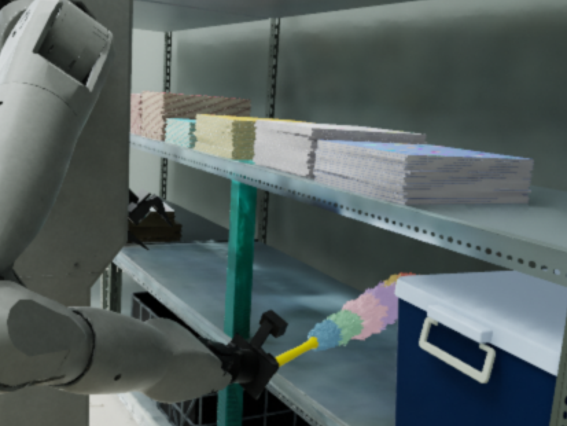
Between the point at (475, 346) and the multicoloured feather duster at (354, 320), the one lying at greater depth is the multicoloured feather duster at (354, 320).
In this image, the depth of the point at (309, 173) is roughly 139 centimetres.
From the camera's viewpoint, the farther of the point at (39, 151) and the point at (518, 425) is the point at (518, 425).
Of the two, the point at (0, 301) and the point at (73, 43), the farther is the point at (73, 43).
